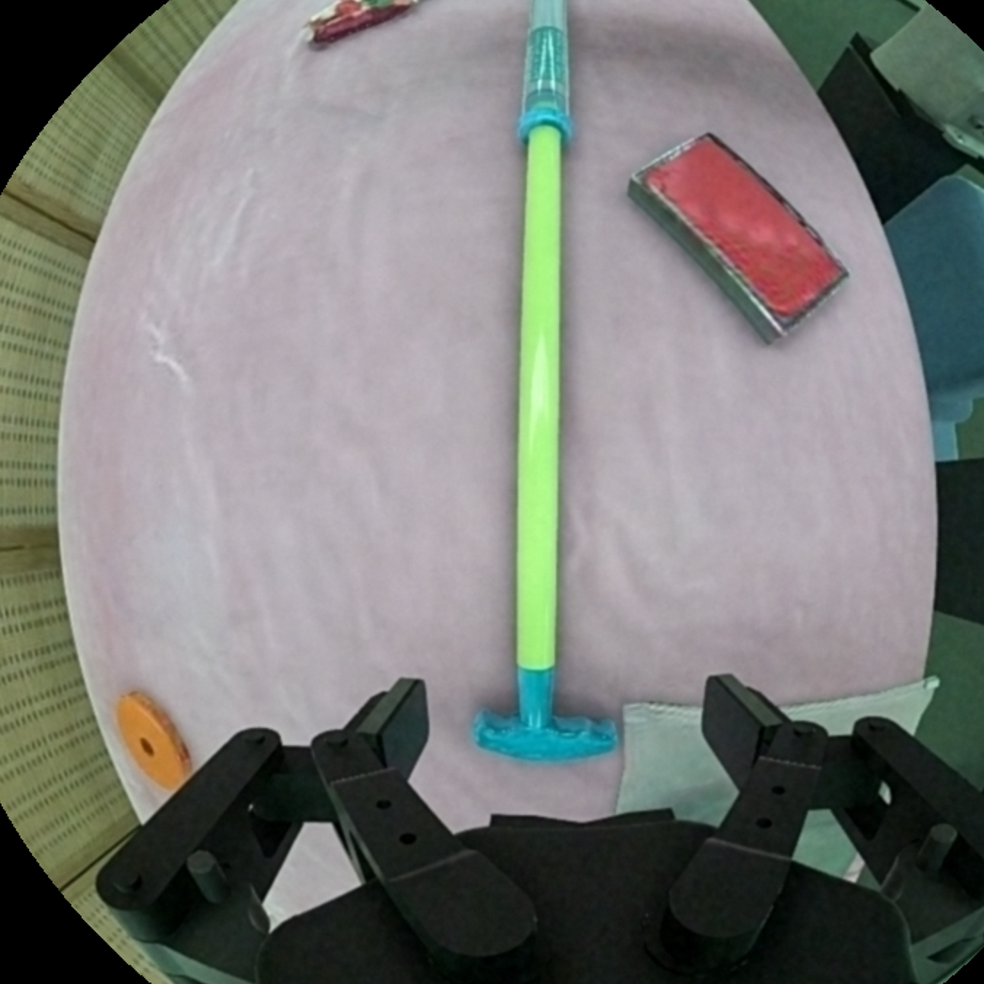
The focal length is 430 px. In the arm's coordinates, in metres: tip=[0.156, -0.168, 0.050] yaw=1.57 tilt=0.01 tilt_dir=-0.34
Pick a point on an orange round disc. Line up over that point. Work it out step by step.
Orange round disc: at (134, 709)
Where the gripper would land: (559, 626)
Offset right in the image ≈ -0.327 m
Offset up in the image ≈ -0.101 m
Image right, in the arm's axes = (cos(yaw), sin(yaw)) = (cos(1.57), sin(1.57)) = (0.001, 1.000)
Image up, in the arm's axes = (-sin(yaw), cos(yaw)) = (-1.000, 0.001)
Move = offset right * image right + offset up * image up = -0.327 * (0.001, 1.000) + (-0.101) * (-1.000, 0.001) = (0.101, -0.327) m
Goal = tip + move = (0.156, -0.168) + (0.101, -0.327) = (0.257, -0.495) m
Length of the move = sqrt(0.101^2 + (-0.327)^2) = 0.342 m
Lined up to begin with (within 0.02 m)? 0.342 >= 0.02, so no
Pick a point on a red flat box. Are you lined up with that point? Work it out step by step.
Red flat box: at (718, 281)
Where the gripper would land: (559, 626)
Offset right in the image ≈ 0.086 m
Offset up in the image ≈ 0.182 m
Image right, in the arm's axes = (cos(yaw), sin(yaw)) = (cos(1.57), sin(1.57)) = (0.001, 1.000)
Image up, in the arm's axes = (-sin(yaw), cos(yaw)) = (-1.000, 0.001)
Move = offset right * image right + offset up * image up = 0.086 * (0.001, 1.000) + 0.182 * (-1.000, 0.001) = (-0.182, 0.086) m
Goal = tip + move = (0.156, -0.168) + (-0.182, 0.086) = (-0.026, -0.082) m
Length of the move = sqrt((-0.182)^2 + 0.086^2) = 0.201 m
Lined up (within 0.02 m)? 0.201 >= 0.02, so no
